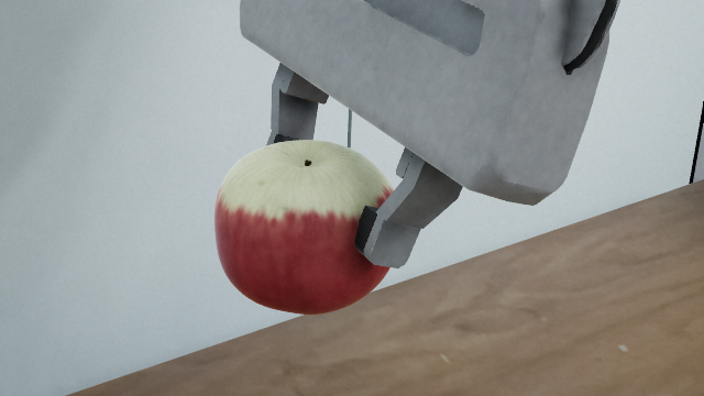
Q: Which is the more faraway one, the point at (x=668, y=380) or the apple seen at (x=285, y=259)?
A: The point at (x=668, y=380), I'd say.
Q: Let me check the distance from the apple seen at (x=285, y=259) to the point at (x=668, y=380). [centimeters]
A: That's roughly 33.2 cm.
Q: Is the point at (x=266, y=275) more in the foreground than the point at (x=154, y=196)? Reply YES or NO.
A: YES
Q: If I'm looking through this camera, how far away is the point at (x=155, y=109)? [centimeters]
A: It's roughly 68.4 cm from the lens.
Q: Is it the case that the point at (x=485, y=116) is closer to the camera than the point at (x=63, y=351)? Reply YES or NO.
A: YES
Q: Find the real distance, not the image one, between the point at (x=266, y=275) and the point at (x=154, y=196). [centimeters]
A: That's roughly 28.4 cm.
Q: If I'm looking through this camera, how far away is the point at (x=238, y=356)? [centimeters]
A: About 68.0 cm.
